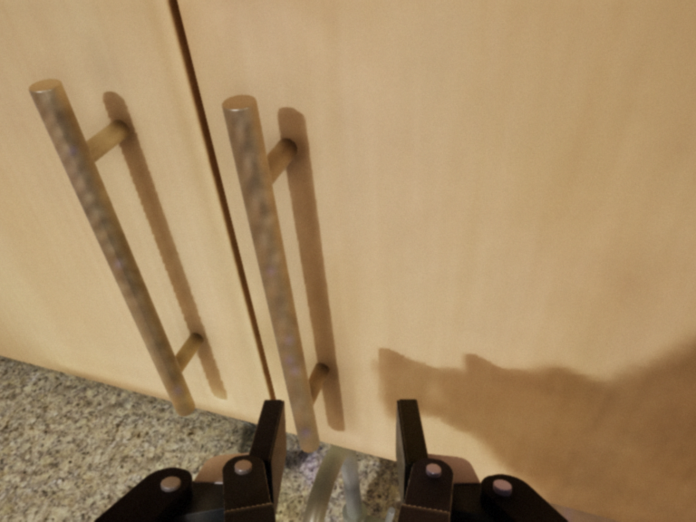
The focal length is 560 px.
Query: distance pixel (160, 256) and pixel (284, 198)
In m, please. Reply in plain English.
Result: The distance is about 0.097 m.
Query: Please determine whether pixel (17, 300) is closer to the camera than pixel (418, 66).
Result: no
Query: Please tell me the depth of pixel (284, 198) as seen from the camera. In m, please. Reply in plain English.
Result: Depth: 0.253 m.
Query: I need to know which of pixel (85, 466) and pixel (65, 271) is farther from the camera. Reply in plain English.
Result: pixel (85, 466)
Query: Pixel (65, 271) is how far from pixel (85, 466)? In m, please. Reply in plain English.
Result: Around 0.834 m, point to point.
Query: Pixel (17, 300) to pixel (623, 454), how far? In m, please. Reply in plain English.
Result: Roughly 0.395 m.
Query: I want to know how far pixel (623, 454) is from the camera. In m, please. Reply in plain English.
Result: Maybe 0.291 m.
